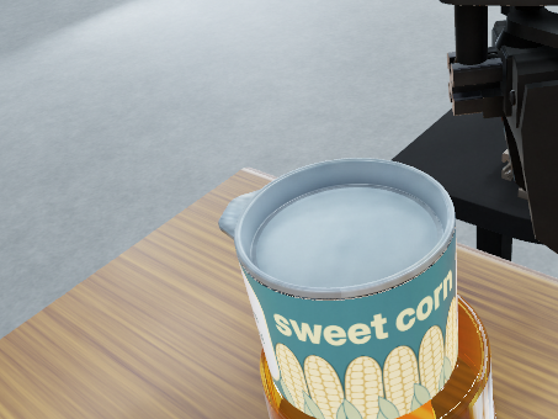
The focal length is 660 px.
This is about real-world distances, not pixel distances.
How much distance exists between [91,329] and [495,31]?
0.793 ft

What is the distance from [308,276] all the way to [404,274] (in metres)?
0.031

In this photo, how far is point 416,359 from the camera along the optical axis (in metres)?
0.190

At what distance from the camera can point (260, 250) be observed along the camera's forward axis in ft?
0.664

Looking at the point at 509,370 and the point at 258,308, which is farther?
the point at 509,370

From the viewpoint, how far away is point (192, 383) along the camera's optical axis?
279mm

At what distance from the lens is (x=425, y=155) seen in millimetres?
459

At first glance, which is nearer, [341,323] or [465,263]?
[341,323]

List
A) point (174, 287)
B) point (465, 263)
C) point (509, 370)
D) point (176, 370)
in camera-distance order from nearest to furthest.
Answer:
point (509, 370), point (176, 370), point (465, 263), point (174, 287)

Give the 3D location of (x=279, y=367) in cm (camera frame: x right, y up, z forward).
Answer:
(0.0, -4.9, 20.4)

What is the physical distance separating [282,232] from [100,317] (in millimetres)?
151

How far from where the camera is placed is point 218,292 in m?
0.322

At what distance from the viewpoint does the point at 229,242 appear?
353 mm

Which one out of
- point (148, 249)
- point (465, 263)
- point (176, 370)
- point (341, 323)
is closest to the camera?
point (341, 323)

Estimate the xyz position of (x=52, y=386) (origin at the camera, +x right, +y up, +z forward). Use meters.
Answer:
(-0.098, -0.076, 0.293)

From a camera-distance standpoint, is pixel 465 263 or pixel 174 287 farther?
pixel 174 287

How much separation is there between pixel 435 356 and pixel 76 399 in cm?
16.3

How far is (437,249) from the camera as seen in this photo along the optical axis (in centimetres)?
17.5

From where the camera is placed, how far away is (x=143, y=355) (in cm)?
29.7

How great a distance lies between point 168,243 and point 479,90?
24.7 centimetres

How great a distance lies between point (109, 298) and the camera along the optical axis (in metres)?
0.333

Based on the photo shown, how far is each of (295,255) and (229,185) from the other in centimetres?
20.5

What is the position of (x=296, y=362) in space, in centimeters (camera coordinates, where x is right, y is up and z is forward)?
(0.5, -4.5, 19.3)
